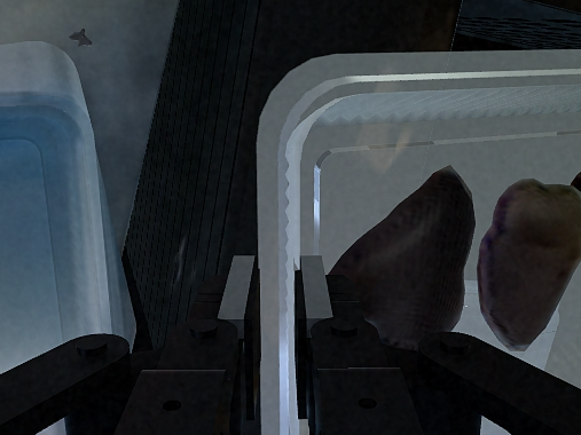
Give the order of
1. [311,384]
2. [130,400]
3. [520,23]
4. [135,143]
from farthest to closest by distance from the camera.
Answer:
[135,143] → [520,23] → [311,384] → [130,400]

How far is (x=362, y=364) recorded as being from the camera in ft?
0.348

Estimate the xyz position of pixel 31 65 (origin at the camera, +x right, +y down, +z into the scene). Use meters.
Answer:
(-0.113, -0.066, 0.291)

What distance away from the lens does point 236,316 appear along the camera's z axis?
125 mm

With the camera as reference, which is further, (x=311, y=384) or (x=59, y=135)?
(x=59, y=135)

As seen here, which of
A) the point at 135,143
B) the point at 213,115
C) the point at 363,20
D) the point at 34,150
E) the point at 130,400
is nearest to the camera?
the point at 130,400

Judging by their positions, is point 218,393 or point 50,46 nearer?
point 218,393

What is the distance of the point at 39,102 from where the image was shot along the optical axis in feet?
0.904

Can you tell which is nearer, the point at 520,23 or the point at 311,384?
the point at 311,384

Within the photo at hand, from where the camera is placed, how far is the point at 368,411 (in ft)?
0.279

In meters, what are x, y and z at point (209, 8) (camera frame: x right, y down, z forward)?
(-0.071, -0.184, 0.582)

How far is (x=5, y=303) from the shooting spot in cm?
31.7

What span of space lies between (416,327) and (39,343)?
219mm

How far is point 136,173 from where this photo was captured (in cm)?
43.3

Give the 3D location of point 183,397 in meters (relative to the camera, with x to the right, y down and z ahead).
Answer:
(-0.014, 0.024, 0.088)

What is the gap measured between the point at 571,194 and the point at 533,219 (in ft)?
0.053

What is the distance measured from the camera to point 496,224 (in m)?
0.203

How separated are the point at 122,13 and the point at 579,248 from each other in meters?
0.306

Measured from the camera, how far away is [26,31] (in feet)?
1.271

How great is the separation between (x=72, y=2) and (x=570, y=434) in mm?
378

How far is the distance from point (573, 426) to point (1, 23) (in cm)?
38.3

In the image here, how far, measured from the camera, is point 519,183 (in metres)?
0.203

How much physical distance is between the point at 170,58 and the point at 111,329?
1.656ft
